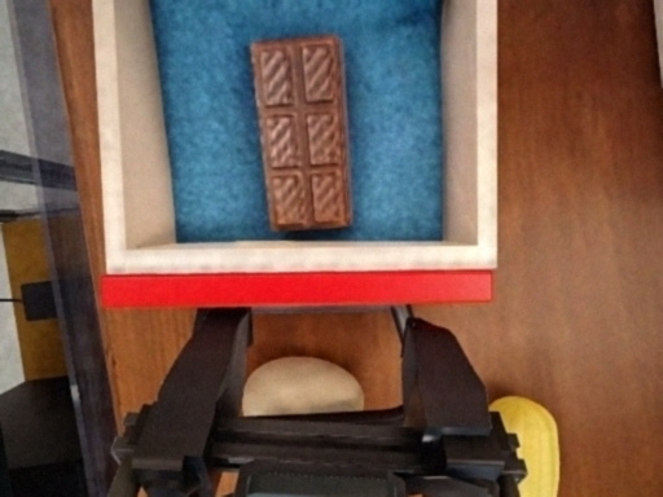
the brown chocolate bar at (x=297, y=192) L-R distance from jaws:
left 0.01 m
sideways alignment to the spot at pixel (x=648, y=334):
right 0.16 m
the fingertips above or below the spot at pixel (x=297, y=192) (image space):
below
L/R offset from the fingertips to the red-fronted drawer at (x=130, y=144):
left 0.06 m
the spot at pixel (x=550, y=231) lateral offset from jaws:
right 0.11 m
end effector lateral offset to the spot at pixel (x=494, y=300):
right 0.08 m
